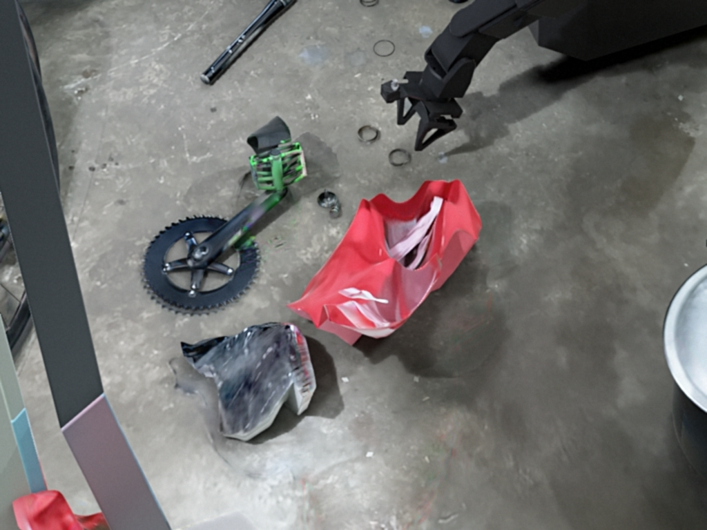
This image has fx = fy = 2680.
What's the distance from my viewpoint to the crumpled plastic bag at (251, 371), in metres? 4.16 metres
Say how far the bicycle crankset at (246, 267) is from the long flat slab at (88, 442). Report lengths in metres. 0.69 metres
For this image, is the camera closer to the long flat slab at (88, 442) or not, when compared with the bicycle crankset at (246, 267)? yes
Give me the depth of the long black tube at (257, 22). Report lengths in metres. 4.64 metres
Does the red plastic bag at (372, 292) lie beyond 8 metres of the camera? no
